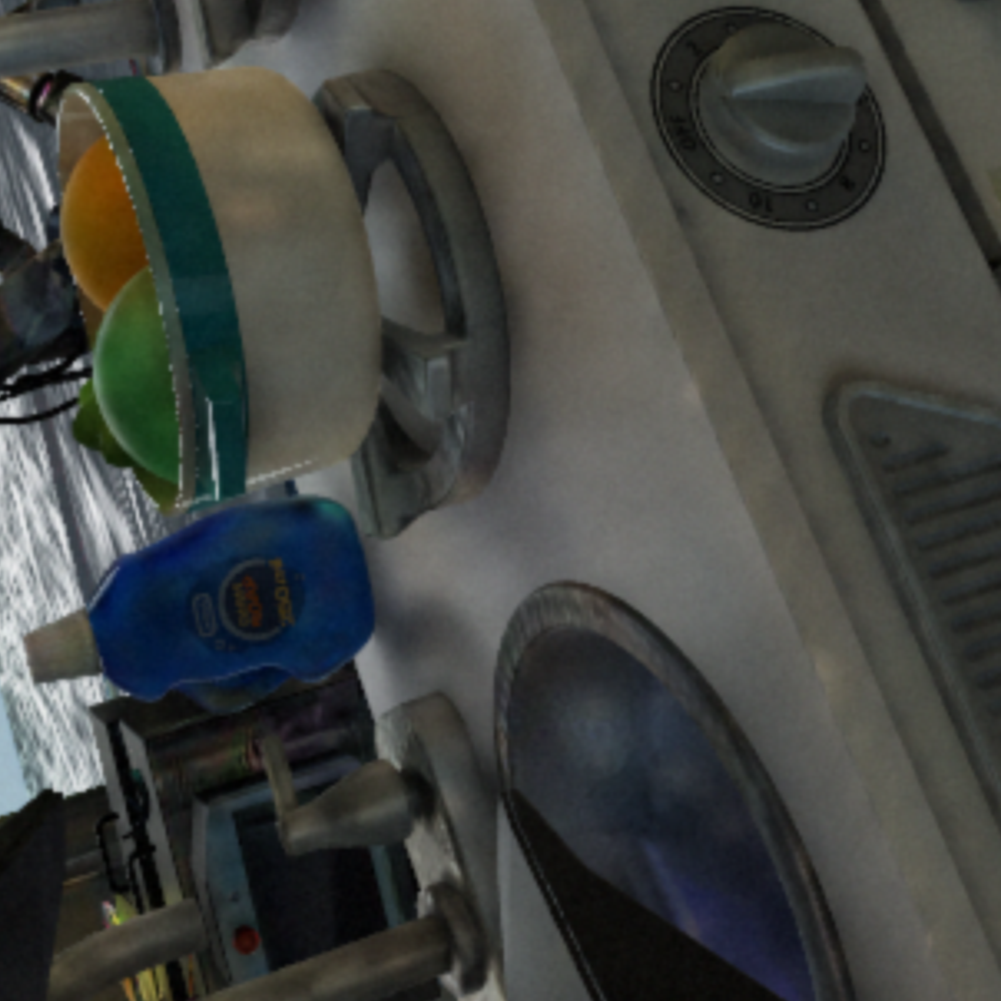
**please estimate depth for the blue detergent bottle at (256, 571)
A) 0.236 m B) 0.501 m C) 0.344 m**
B

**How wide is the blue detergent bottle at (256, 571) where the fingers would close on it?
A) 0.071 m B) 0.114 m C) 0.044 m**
A

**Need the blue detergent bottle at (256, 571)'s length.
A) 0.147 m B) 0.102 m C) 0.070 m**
B

